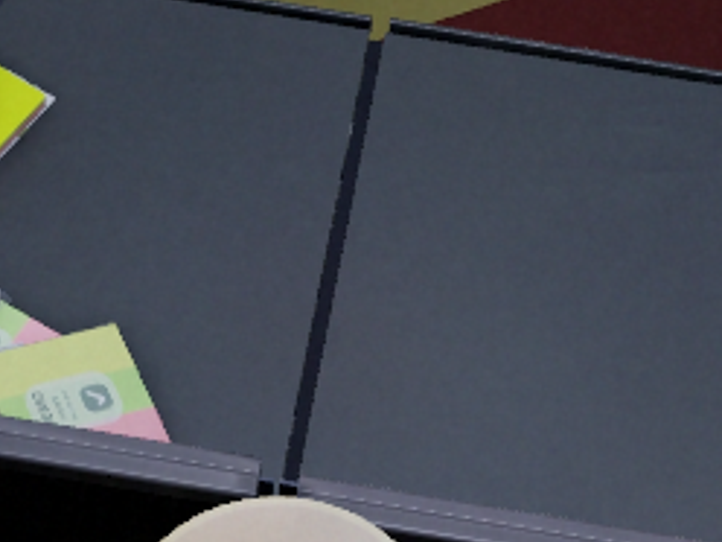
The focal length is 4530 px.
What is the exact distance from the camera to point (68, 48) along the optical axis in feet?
7.87

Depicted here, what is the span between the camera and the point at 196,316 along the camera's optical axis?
2.31 m

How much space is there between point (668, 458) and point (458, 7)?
5.363 ft

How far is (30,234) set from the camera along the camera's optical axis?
233.3 centimetres

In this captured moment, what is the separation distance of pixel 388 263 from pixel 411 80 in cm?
11.8

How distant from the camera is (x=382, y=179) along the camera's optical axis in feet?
7.75

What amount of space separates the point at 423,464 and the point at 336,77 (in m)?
0.24

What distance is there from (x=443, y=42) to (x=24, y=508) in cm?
38.4

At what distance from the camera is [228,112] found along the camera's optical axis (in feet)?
7.81

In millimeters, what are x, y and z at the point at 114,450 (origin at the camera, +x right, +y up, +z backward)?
(-116, -85, -2142)

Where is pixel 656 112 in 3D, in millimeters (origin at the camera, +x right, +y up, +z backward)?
(156, 84, -2396)

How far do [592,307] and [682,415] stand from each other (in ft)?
0.25

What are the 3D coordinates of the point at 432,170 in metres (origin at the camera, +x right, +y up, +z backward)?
(0.037, 0.052, -2.368)

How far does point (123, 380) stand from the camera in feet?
7.44

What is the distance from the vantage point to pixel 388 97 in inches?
94.18

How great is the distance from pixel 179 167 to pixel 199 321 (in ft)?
0.32

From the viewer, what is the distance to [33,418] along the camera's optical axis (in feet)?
7.36

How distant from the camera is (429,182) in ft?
7.75
